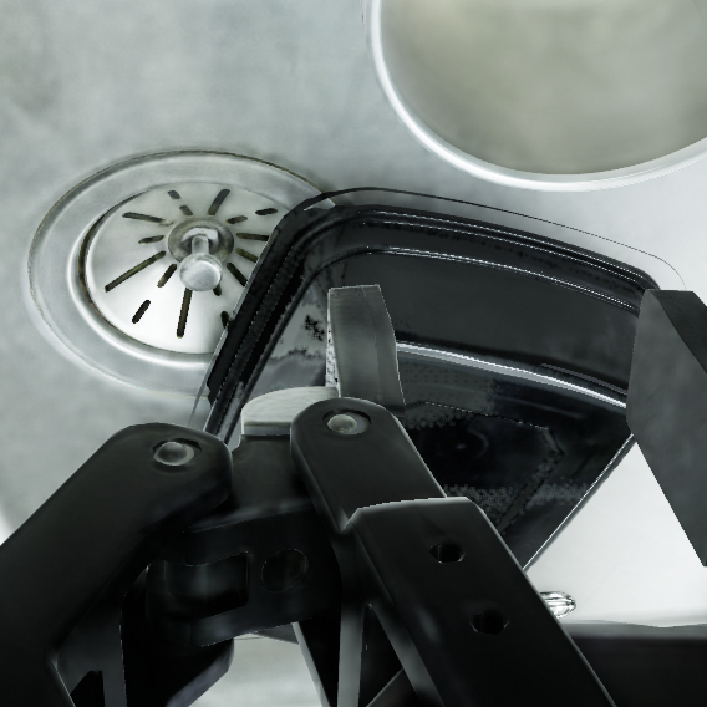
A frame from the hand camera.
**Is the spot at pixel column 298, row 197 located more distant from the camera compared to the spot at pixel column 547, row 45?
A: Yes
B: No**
A

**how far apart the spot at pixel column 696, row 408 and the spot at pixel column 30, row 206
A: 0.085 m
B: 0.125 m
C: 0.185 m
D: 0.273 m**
D

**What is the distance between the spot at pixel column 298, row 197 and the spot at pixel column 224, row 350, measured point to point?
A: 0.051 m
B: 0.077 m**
B

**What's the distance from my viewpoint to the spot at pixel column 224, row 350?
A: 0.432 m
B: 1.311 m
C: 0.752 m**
A

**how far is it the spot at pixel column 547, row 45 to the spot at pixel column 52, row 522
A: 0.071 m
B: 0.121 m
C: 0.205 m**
C

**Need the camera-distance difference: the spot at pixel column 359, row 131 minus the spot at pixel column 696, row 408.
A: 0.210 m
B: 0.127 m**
A

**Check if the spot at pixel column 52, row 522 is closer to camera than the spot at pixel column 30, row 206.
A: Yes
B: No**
A

